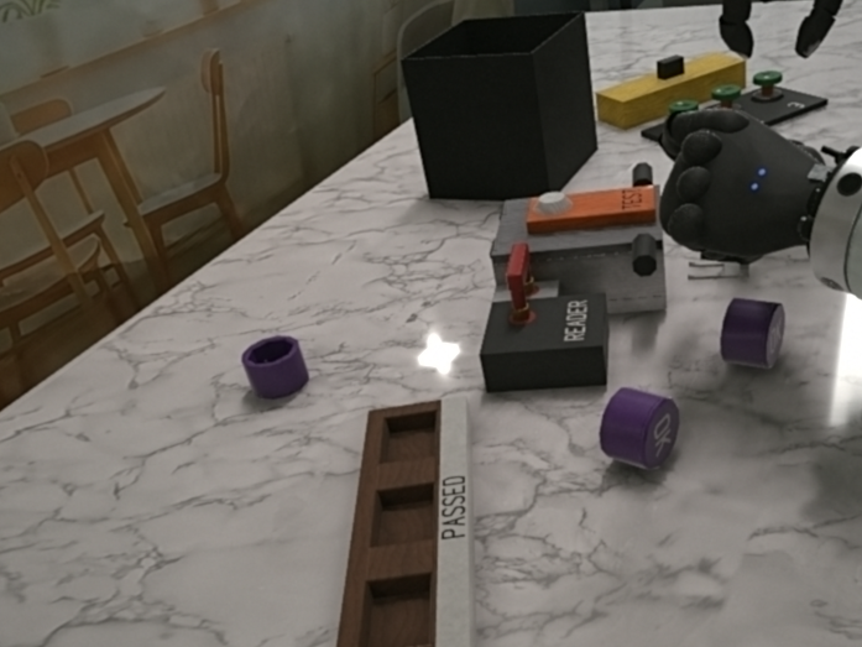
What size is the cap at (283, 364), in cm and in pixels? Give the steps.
Physical size ≈ 4.4 cm
Opposite edges: (247, 377), (304, 358)
Apparent size = sqrt((304 - 247)^2 + (377 - 358)^2) = 60 px
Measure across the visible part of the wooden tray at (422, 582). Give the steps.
Physical size ≈ 7.1 cm
Opposite edges: (348, 551), (474, 548)
Apparent size = sqrt((474 - 348)^2 + (551 - 548)^2) = 126 px
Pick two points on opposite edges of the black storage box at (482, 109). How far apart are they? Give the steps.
Physical size ≈ 19.6 cm
Opposite edges: (412, 117), (593, 99)
Apparent size = sqrt((593 - 412)^2 + (117 - 99)^2) = 182 px
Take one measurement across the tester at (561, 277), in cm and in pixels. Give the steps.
Physical size ≈ 12.9 cm
Opposite edges: (496, 282), (665, 271)
Apparent size = sqrt((665 - 496)^2 + (282 - 271)^2) = 169 px
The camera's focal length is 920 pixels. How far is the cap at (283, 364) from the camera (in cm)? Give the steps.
Distance from the camera = focal length * physical size / apparent size = 920 * 4.4 / 60 = 67.5 cm
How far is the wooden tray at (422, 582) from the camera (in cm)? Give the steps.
Distance from the camera = focal length * physical size / apparent size = 920 * 7.1 / 126 = 51.8 cm
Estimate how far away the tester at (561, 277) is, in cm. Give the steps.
Distance from the camera = focal length * physical size / apparent size = 920 * 12.9 / 169 = 70.2 cm
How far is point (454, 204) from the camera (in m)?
0.956
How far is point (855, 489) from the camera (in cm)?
52.1
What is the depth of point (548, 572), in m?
0.507
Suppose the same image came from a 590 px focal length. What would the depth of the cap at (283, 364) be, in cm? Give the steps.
Distance from the camera = focal length * physical size / apparent size = 590 * 4.4 / 60 = 43.3 cm
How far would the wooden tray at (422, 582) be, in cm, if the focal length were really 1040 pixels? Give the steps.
Distance from the camera = focal length * physical size / apparent size = 1040 * 7.1 / 126 = 58.6 cm
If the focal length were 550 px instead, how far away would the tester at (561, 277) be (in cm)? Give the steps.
Distance from the camera = focal length * physical size / apparent size = 550 * 12.9 / 169 = 42.0 cm
